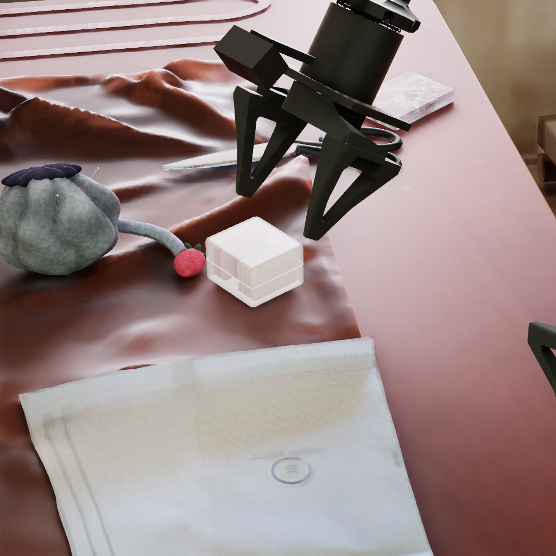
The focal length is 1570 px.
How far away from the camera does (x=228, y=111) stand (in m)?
1.353

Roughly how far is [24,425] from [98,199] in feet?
0.643

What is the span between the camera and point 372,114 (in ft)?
3.513

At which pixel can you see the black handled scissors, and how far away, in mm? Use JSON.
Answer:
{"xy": [229, 159], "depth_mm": 1275}

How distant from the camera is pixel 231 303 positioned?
1.122 metres

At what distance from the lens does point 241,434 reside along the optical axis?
99.4 centimetres

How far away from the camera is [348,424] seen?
3.277ft

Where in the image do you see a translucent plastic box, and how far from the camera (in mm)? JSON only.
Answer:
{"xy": [266, 262], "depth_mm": 1101}

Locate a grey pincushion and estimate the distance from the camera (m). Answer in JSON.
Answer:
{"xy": [40, 207], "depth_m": 1.109}

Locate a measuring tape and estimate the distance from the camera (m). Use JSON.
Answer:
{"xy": [266, 4], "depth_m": 1.550}

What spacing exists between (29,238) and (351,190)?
0.756ft

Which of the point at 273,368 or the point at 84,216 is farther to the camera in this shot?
the point at 84,216

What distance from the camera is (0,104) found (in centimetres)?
135.4

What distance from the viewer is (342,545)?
91.0 centimetres

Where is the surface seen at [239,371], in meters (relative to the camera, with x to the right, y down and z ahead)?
(-0.025, 0.061, 1.026)

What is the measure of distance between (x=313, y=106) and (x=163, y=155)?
25.0cm

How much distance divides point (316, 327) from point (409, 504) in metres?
0.193

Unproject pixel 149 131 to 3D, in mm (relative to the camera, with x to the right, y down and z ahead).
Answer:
(-108, -123, 1317)

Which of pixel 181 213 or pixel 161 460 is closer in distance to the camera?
pixel 161 460

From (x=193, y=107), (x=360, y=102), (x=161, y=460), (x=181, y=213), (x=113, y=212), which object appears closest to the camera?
(x=161, y=460)

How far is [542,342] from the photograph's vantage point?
0.842m
